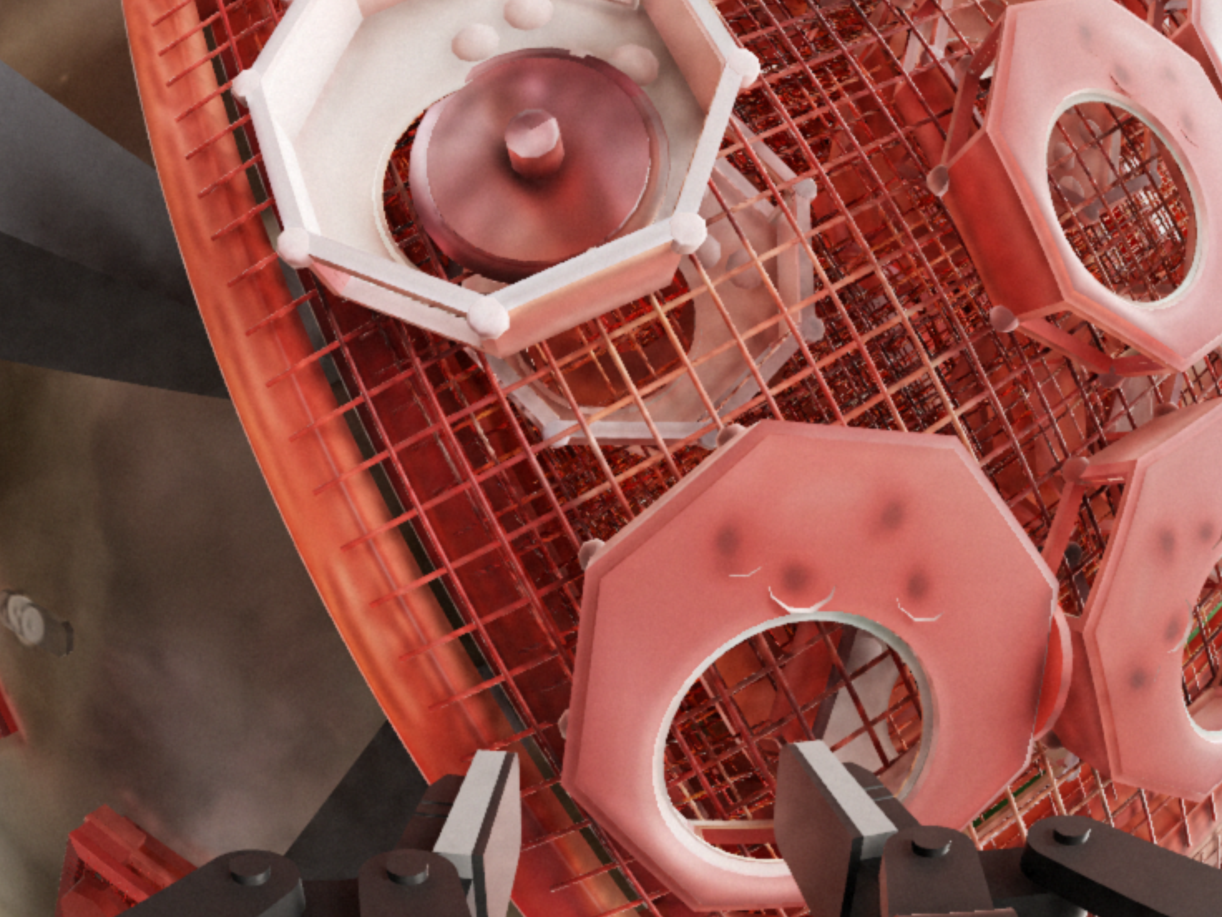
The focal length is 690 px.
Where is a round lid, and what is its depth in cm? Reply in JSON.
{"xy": [585, 142], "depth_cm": 17.7}
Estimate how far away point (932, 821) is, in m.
0.124
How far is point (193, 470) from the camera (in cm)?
95.6
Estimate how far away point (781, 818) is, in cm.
10.1
